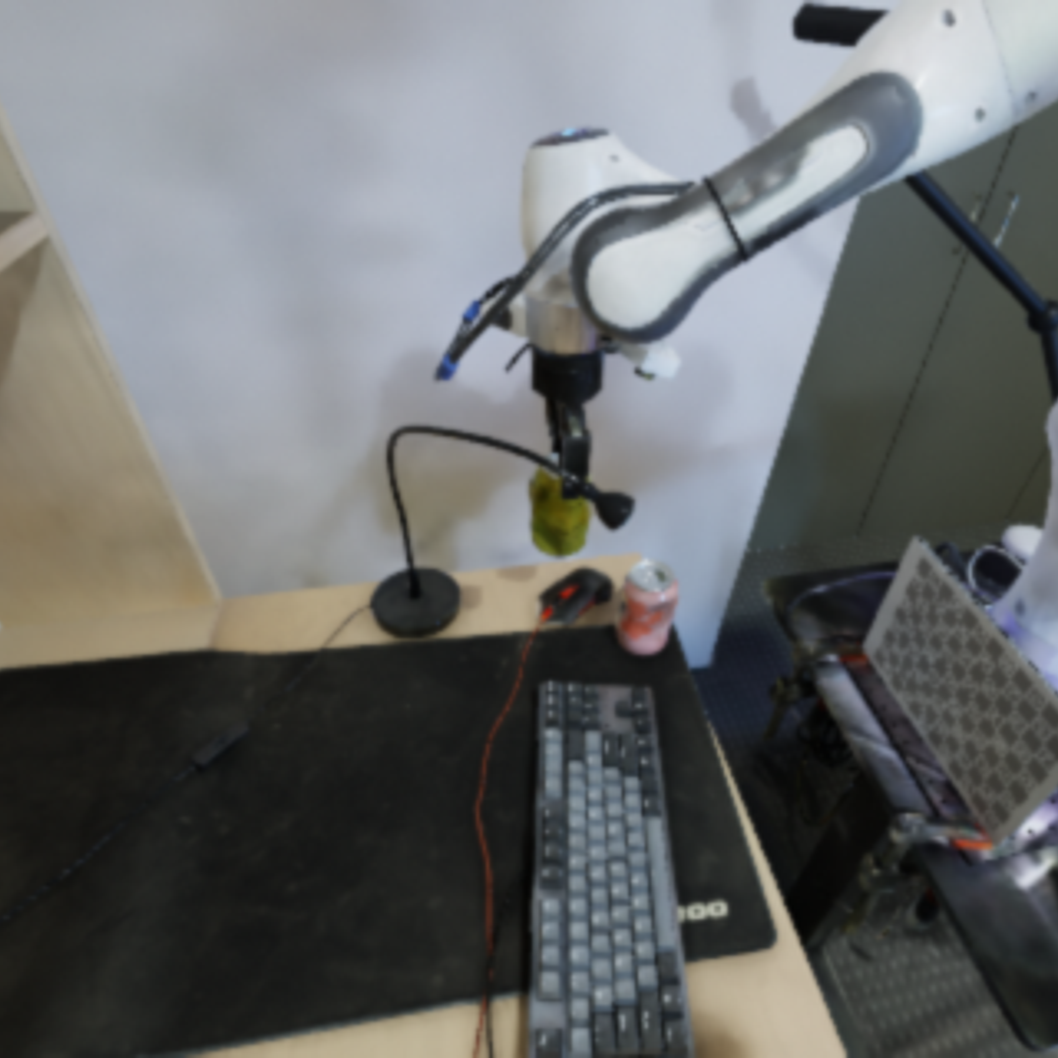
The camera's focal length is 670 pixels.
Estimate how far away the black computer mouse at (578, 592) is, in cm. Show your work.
Actual span ≈ 10.9 cm
Edge pixels: (539, 617), (607, 575)
Apparent span = √((607 − 539)² + (617 − 575)²) = 80 px
Depth = focal length × actual span / apparent span = 670 × 10.9 / 80 = 91.3 cm
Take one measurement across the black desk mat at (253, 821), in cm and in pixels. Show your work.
Actual span ≈ 41.0 cm
Edge pixels: (238, 651), (273, 1041)
Apparent span = √((273 − 238)² + (1041 − 651)²) = 392 px
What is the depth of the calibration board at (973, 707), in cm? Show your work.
Actual span ≈ 26.9 cm
Edge pixels: (881, 605), (1051, 794)
Apparent span = √((1051 − 881)² + (794 − 605)²) = 254 px
Depth = focal length × actual span / apparent span = 670 × 26.9 / 254 = 71.0 cm
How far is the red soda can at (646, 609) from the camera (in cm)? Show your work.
Actual span ≈ 11.9 cm
Edge pixels: (636, 654), (657, 562)
Apparent span = √((657 − 636)² + (654 − 562)²) = 94 px
Depth = focal length × actual span / apparent span = 670 × 11.9 / 94 = 84.8 cm
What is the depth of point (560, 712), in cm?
74.1
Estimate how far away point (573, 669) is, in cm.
83.1
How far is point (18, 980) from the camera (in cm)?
53.1
